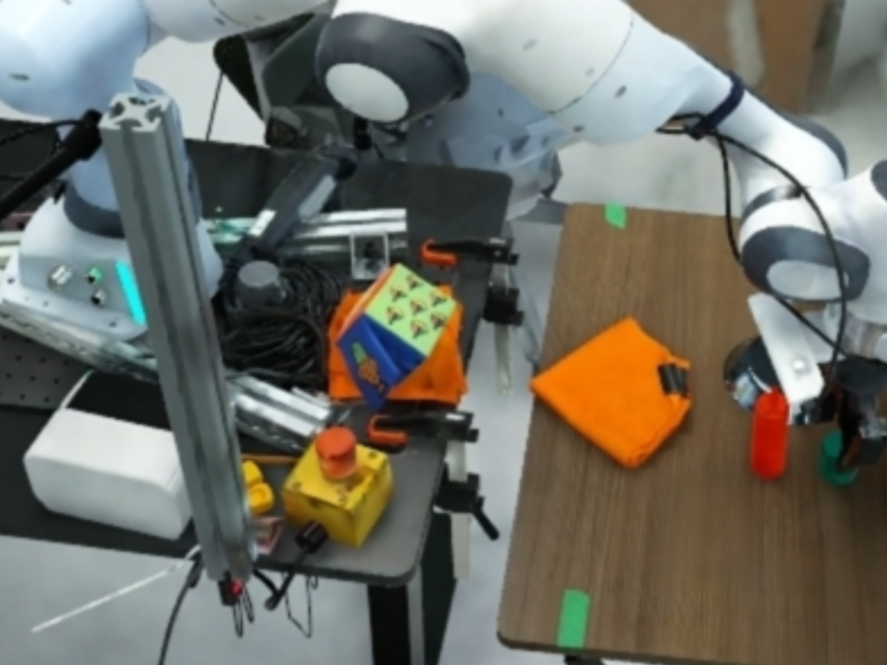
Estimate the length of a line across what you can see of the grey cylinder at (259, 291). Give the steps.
Real size ≈ 6.6 cm
Edge pixels: (224, 303), (285, 283)
Size in pixels = √((285 - 224)² + (303 - 283)²) = 64 px
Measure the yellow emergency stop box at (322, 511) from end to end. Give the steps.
Real size ≈ 10.9 cm
Edge pixels: (299, 548), (365, 447)
Size in pixels = √((365 - 299)² + (548 - 447)²) = 121 px
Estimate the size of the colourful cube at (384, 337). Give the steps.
Real size ≈ 11.8 cm
Edge pixels: (351, 374), (432, 286)
Size in pixels = √((432 - 351)² + (374 - 286)²) = 120 px
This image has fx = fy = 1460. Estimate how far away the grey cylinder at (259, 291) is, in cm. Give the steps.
Depth = focal length × real size / size in pixels = 1460 × 6.6 / 64 = 150.6 cm
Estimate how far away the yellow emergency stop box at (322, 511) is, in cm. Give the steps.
Depth = focal length × real size / size in pixels = 1460 × 10.9 / 121 = 131.5 cm
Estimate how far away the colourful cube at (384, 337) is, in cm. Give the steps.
Depth = focal length × real size / size in pixels = 1460 × 11.8 / 120 = 143.6 cm
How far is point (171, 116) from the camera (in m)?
1.02
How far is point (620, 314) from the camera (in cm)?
165.4
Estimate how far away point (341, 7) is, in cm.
113.8
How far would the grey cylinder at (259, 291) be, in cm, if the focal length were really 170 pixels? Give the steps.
Depth = focal length × real size / size in pixels = 170 × 6.6 / 64 = 17.5 cm
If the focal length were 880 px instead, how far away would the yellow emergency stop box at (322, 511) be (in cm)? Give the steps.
Depth = focal length × real size / size in pixels = 880 × 10.9 / 121 = 79.3 cm
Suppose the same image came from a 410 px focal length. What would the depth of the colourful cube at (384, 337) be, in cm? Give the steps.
Depth = focal length × real size / size in pixels = 410 × 11.8 / 120 = 40.3 cm
